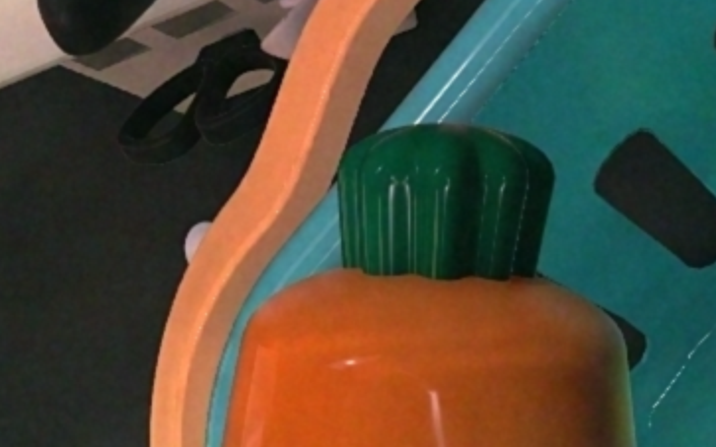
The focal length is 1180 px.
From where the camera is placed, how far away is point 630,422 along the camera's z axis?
90 mm

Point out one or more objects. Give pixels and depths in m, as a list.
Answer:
- black scissors [231, 48]: 0.268 m

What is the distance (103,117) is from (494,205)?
278 millimetres

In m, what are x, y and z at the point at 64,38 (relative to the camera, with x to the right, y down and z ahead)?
(-0.041, -0.026, 0.165)

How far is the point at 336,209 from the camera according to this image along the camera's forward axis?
0.166m

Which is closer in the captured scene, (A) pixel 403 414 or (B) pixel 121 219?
(A) pixel 403 414

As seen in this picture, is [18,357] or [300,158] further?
[18,357]

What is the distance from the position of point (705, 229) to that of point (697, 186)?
0.010 metres

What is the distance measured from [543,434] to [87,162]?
0.286 metres

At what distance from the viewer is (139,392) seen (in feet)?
1.083

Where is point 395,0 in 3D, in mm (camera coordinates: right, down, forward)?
(6, -33, 175)

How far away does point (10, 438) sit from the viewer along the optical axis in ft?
1.133

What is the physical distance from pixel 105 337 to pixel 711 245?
16.9cm

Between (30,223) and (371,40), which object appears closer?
(371,40)

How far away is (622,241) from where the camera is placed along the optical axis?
222 millimetres

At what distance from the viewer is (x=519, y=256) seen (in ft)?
0.300

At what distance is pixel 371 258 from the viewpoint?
0.089 meters

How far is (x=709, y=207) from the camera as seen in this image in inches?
10.85
